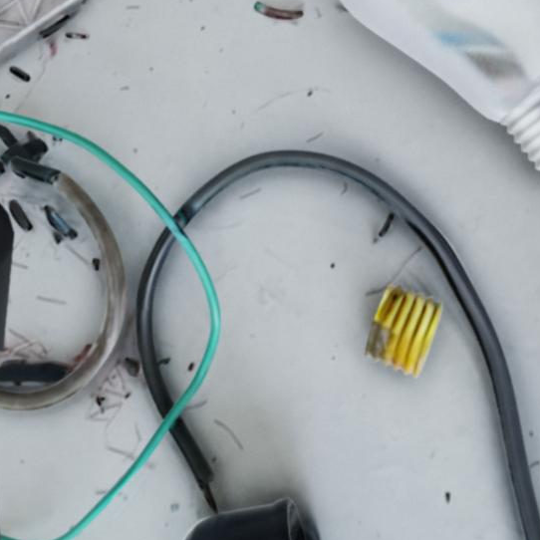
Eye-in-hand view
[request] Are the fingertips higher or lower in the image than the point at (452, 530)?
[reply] higher
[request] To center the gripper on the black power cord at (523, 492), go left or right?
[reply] right
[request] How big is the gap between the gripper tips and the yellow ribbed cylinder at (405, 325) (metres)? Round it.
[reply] 0.12 metres
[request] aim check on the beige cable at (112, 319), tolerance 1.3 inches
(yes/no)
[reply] no
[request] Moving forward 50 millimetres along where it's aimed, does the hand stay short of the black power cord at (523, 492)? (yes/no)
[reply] yes
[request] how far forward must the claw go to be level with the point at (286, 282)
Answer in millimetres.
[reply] 149 millimetres
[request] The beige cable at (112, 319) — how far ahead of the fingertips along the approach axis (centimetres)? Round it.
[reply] 14 centimetres
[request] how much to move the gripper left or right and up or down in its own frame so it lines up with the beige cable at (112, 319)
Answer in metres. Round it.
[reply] left 0.07 metres, down 0.03 metres
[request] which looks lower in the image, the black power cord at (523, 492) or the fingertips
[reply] the black power cord at (523, 492)
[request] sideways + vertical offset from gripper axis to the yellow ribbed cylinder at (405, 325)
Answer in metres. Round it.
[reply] right 0.04 metres, down 0.02 metres
